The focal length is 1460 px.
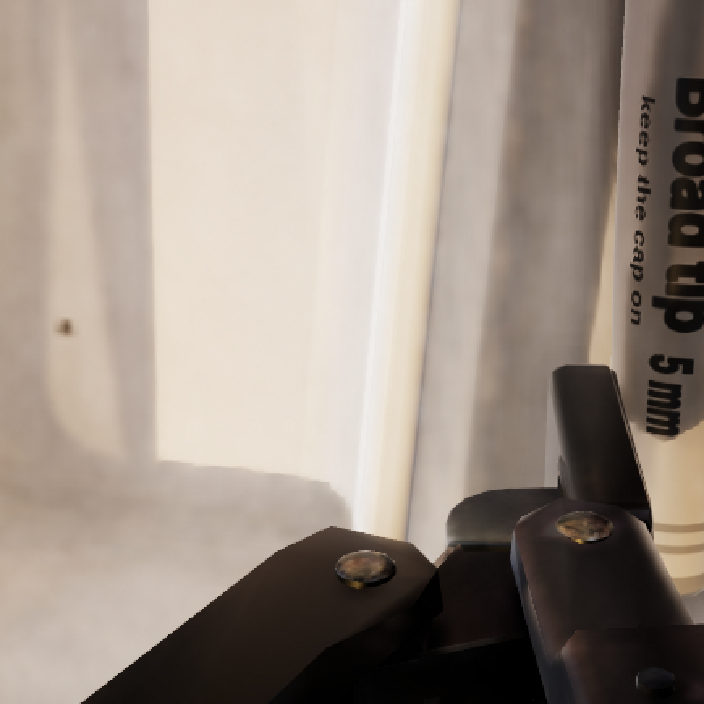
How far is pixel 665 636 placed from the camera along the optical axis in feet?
0.333

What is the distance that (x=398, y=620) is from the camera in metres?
0.114

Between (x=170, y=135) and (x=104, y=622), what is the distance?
6.4 centimetres

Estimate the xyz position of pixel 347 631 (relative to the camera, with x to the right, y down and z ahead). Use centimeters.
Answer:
(0.0, 2.0, 11.2)

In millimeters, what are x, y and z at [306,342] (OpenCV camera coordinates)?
(-6, -1, 202)

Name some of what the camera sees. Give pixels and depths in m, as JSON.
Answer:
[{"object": "marker pen", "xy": [667, 136], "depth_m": 0.168}]

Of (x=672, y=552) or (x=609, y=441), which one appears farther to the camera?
(x=672, y=552)

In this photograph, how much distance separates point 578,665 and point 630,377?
88 mm

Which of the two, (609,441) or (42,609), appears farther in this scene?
(42,609)

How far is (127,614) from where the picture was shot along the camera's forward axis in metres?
0.200

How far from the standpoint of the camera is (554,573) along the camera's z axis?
11.7 cm

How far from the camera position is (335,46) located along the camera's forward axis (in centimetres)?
18.6

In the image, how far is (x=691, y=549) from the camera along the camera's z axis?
0.622ft

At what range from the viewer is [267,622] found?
11.3 cm

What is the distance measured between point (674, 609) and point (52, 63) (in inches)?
4.63

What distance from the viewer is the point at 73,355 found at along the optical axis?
207 mm

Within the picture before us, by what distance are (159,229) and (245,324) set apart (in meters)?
0.017
